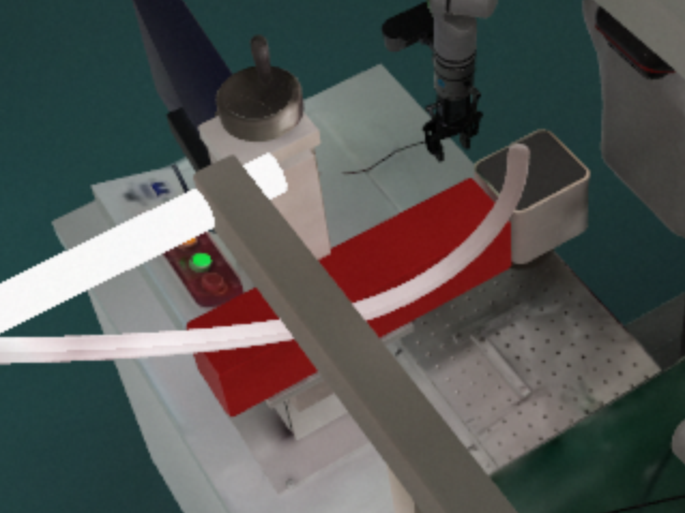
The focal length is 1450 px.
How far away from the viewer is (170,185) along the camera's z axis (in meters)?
2.275

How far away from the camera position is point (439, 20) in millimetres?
1900

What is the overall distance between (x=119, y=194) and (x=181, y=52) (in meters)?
0.483

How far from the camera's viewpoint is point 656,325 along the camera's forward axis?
2592mm

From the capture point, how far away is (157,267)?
214.1 cm

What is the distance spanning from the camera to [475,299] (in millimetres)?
2109

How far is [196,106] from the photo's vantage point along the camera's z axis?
1820 millimetres

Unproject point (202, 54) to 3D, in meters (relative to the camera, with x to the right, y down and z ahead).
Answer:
(-0.170, -0.246, 1.767)

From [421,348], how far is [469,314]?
89 mm

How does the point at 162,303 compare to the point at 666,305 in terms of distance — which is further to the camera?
the point at 666,305

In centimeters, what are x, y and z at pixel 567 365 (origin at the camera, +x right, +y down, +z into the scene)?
(31.5, 15.3, 202.5)

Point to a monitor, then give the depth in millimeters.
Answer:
[164, 26], 1846 millimeters

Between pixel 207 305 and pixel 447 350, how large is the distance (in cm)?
35.1

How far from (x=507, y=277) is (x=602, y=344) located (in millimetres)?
178

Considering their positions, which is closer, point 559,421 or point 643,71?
point 643,71

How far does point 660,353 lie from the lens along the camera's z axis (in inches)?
98.67

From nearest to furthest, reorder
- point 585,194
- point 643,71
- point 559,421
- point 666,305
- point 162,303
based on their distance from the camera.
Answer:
point 643,71, point 585,194, point 559,421, point 162,303, point 666,305

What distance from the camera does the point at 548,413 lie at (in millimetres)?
1974
